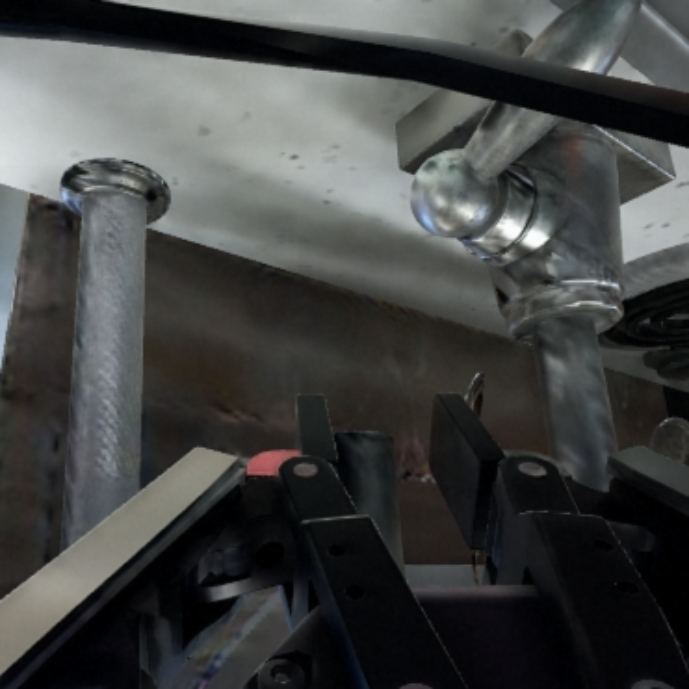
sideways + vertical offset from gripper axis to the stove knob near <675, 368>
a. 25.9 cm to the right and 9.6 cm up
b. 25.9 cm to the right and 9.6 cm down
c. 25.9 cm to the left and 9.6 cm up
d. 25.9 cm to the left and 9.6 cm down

b

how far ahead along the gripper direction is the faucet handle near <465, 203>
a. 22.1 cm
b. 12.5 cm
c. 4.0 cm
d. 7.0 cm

c

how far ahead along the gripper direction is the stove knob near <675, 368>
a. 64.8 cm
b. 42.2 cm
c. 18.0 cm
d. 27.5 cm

d

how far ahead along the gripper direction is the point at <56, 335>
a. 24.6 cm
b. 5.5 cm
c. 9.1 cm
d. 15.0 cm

c

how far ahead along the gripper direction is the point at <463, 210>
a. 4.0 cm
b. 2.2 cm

a

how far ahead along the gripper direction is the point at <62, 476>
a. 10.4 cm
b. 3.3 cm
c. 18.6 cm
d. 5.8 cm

d

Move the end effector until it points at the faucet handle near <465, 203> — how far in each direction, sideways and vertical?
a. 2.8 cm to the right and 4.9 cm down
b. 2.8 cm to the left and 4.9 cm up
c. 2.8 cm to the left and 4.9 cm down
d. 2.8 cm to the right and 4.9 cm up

d

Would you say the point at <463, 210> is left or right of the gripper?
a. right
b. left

a

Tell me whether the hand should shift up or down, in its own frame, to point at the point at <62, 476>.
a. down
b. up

a

